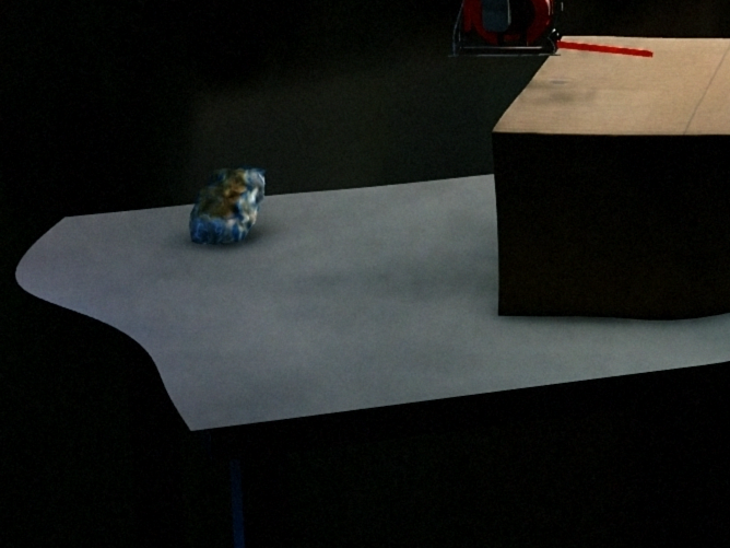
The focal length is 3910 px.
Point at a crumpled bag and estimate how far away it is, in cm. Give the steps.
Position in the image: (220, 218)
Opposite edges: (195, 203), (259, 206)
Span in the image = √((259 − 195)² + (206 − 203)²) = 64 px
Actual span ≈ 4.6 cm
Depth = focal length × actual span / span in the image = 3910 × 4.6 / 64 = 281.0 cm
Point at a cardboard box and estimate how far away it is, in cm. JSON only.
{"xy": [687, 186], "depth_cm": 253.3}
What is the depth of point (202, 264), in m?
2.724
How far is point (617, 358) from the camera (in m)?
2.482
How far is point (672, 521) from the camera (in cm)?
299.6
